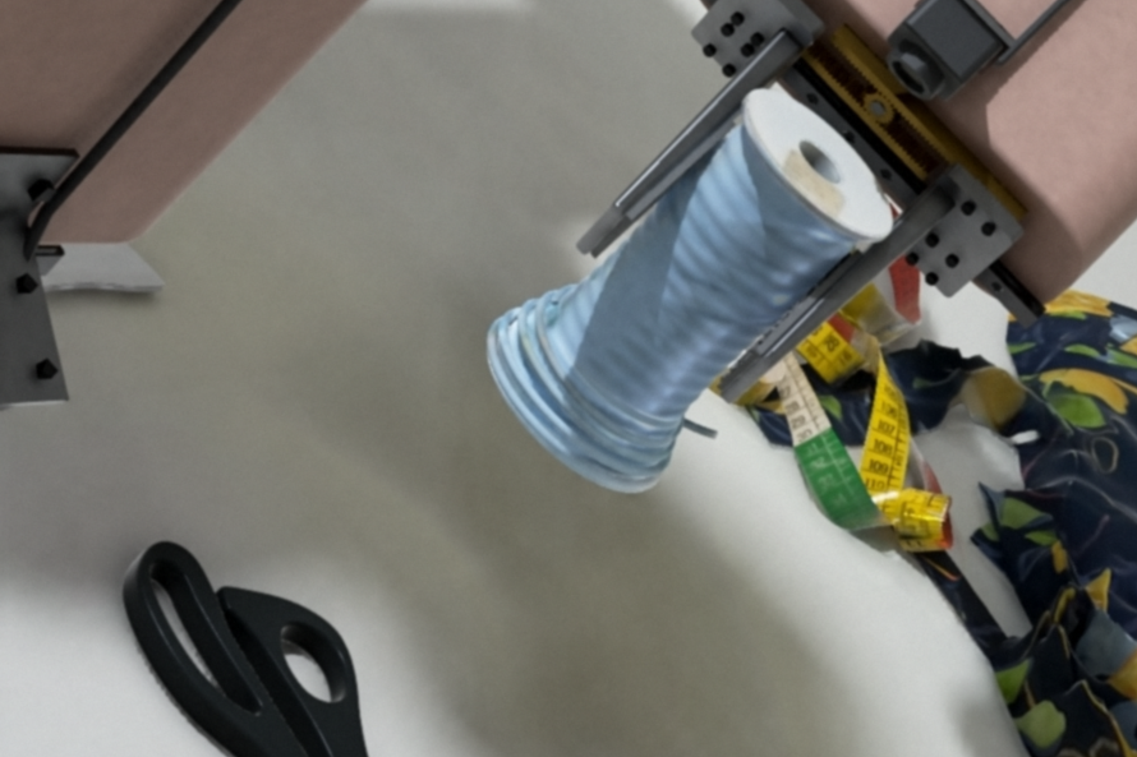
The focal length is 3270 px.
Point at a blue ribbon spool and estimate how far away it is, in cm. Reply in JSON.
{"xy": [611, 382], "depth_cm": 89.6}
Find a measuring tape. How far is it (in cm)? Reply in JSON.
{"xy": [883, 460], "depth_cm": 139.6}
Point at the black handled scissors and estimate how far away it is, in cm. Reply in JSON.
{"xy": [297, 744], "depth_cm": 96.2}
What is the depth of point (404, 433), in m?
1.150
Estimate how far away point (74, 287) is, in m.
1.057
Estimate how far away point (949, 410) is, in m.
1.513
